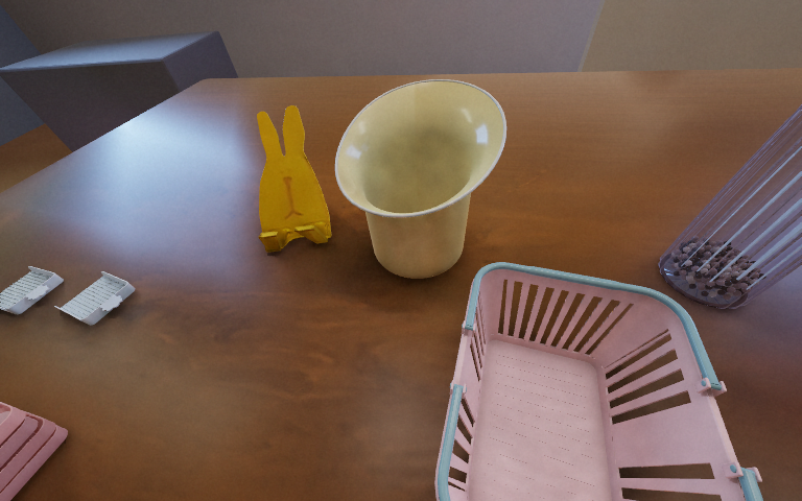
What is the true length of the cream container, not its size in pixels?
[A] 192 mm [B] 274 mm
[A]
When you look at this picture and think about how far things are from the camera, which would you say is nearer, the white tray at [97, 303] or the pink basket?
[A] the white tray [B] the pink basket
[B]
